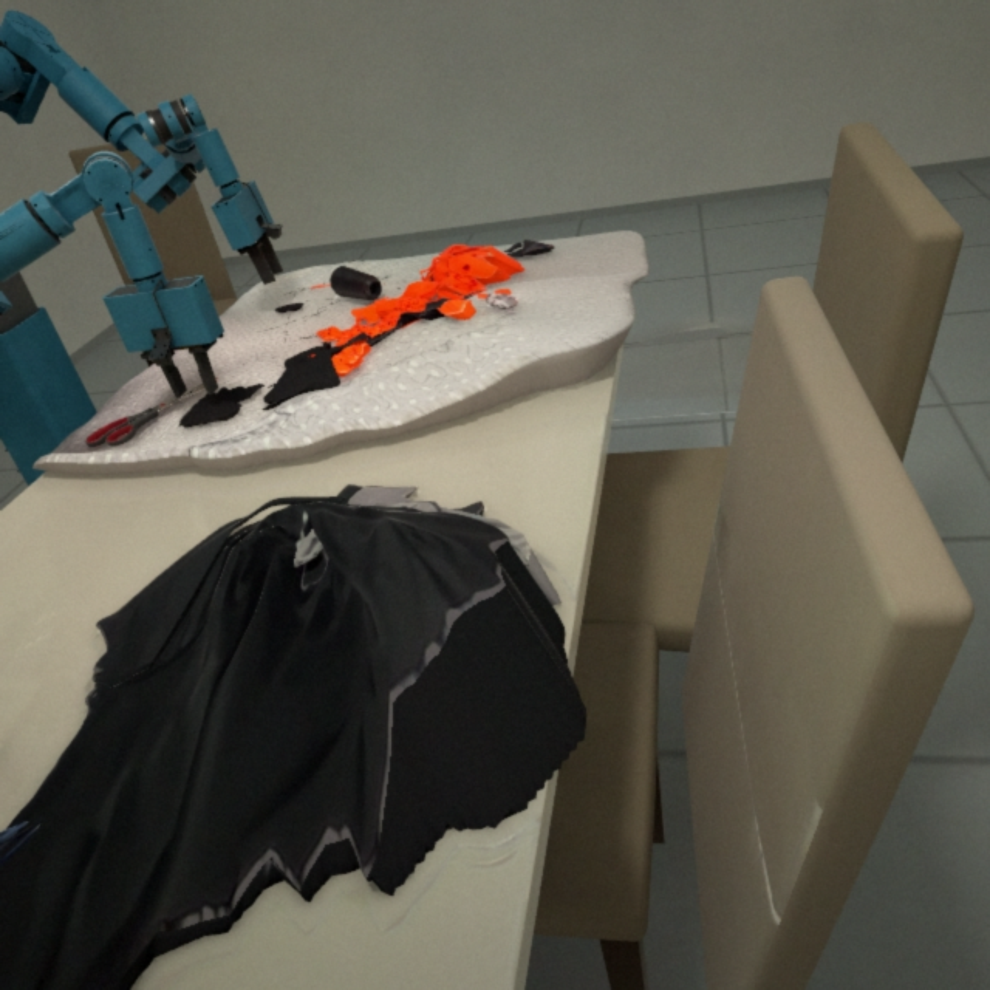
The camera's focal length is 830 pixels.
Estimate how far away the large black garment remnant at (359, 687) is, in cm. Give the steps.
Actual size: about 48.0 cm
Opposite edges: (22, 809), (558, 616)
Apparent size = sqrt((558 - 22)^2 + (809 - 616)^2) = 570 px
Depth = focal length * actual size / apparent size = 830 * 48.0 / 570 = 69.9 cm
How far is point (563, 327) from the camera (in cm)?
117.8
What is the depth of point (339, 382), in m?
1.233
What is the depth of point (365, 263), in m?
1.804
